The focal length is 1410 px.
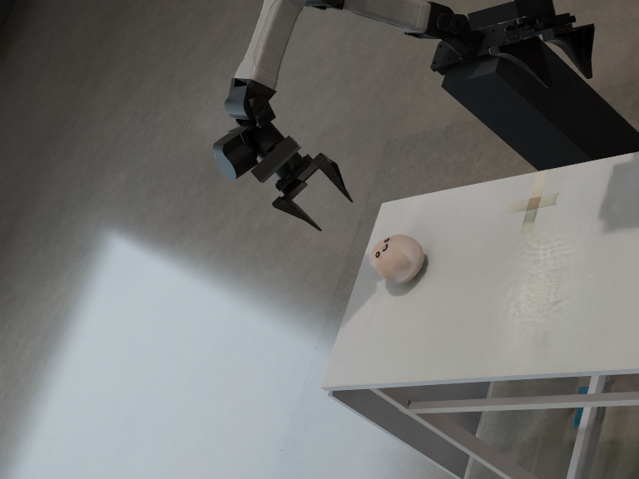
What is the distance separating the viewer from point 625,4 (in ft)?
12.231

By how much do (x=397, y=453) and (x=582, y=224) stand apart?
131.8 centimetres

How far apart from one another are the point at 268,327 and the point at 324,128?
0.724 m

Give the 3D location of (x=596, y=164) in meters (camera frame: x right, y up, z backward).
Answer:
(0.457, 0.124, -2.330)

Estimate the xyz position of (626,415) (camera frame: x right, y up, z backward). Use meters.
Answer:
(0.652, -0.373, -3.003)

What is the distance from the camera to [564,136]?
2.798 m

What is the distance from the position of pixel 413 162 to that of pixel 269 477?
0.984m

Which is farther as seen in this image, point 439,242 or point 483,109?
point 483,109

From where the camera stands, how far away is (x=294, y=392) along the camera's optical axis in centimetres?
388.1

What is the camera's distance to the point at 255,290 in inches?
168.91

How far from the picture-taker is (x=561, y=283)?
2.244 m

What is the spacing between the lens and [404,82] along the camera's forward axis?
4295 mm

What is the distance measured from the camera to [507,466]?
2795 mm

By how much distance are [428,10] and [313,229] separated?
65.50 inches

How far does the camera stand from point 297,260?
4.209 metres

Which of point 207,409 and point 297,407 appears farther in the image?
point 207,409

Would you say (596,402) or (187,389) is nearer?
(596,402)
